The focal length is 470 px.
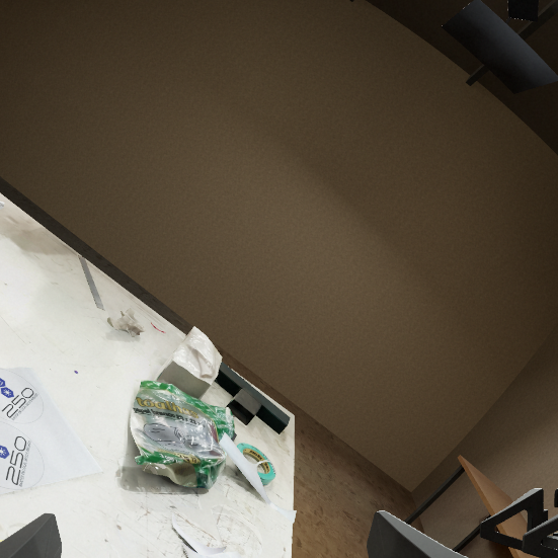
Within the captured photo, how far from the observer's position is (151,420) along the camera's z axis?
81.0 centimetres

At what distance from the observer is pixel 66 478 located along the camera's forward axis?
557mm

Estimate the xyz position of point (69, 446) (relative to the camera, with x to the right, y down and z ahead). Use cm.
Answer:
(-30.7, 24.7, 61.9)

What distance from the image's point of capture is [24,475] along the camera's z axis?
50.6 cm

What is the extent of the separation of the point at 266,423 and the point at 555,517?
958 mm

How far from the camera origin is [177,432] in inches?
31.23

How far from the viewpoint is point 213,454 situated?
790 millimetres

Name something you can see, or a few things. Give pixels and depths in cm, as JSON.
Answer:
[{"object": "shiny wrapped box", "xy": [190, 367], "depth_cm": 98.2}]

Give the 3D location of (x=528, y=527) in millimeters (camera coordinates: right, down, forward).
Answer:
(260, 236, 385)

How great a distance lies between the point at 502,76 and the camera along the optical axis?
1460 mm

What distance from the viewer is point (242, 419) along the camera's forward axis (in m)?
1.12

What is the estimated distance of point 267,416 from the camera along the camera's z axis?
47.13 inches

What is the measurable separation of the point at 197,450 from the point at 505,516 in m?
0.56
